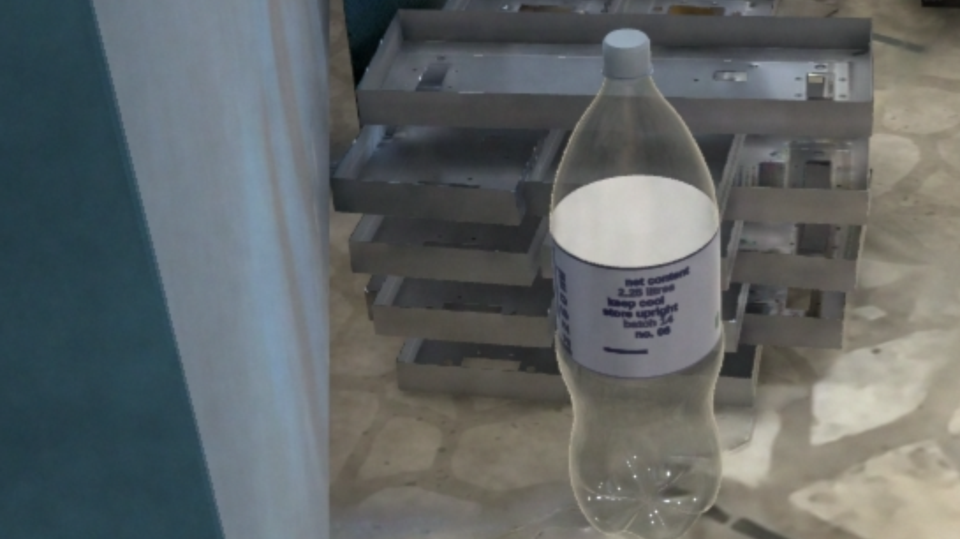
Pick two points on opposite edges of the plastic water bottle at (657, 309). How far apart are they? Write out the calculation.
Real size ≈ 10.4 cm
Edge pixels: (556, 313), (720, 308)
Size in pixels = sqrt((720 - 556)^2 + (313 - 308)^2) = 164 px
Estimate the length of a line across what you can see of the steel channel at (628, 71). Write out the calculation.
Real size ≈ 38.9 cm
Edge pixels: (368, 65), (873, 77)
Size in pixels = sqrt((873 - 368)^2 + (77 - 65)^2) = 505 px
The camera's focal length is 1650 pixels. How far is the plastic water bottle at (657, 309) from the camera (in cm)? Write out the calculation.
Distance = focal length * real size / size in pixels = 1650 * 10.4 / 164 = 104.6 cm
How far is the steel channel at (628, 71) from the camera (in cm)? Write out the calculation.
Distance = focal length * real size / size in pixels = 1650 * 38.9 / 505 = 127.1 cm
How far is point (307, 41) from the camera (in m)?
1.28
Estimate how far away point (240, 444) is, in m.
0.68
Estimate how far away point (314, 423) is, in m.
0.99
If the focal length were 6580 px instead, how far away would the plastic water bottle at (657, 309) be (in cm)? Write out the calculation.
Distance = focal length * real size / size in pixels = 6580 * 10.4 / 164 = 417.3 cm
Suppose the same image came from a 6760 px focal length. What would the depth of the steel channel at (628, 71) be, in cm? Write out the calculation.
Distance = focal length * real size / size in pixels = 6760 * 38.9 / 505 = 520.7 cm
